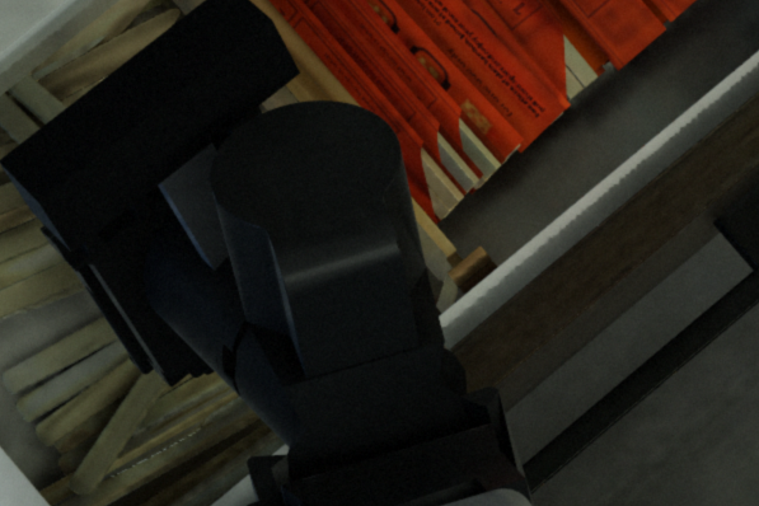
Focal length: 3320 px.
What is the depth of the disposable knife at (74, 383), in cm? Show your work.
Real size ≈ 3.0 cm
Endpoints: (49, 345), (94, 414)
Size in pixels = √((94 − 49)² + (414 − 345)²) = 82 px
Depth = focal length × real size ÷ size in pixels = 3320 × 3.0 ÷ 82 = 121.5 cm
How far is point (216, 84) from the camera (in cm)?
100.8
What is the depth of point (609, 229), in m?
1.128
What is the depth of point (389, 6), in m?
1.209
